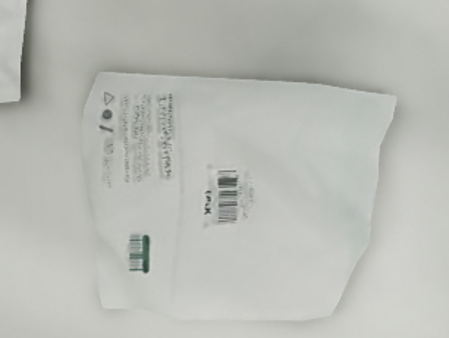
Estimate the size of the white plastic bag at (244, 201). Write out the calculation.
Physical span: about 18.3 cm
Endpoints: (86, 193), (372, 208)
Span in the image = sqrt((372 - 86)^2 + (208 - 193)^2) = 286 px
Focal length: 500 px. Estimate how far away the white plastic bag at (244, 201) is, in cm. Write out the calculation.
Distance from the camera = focal length * physical span / span in the image = 500 * 18.3 / 286 = 32.0 cm
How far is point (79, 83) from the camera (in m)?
0.320
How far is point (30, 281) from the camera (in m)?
0.329
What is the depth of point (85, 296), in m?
0.328
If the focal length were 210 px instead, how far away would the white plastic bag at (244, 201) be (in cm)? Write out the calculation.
Distance from the camera = focal length * physical span / span in the image = 210 * 18.3 / 286 = 13.4 cm
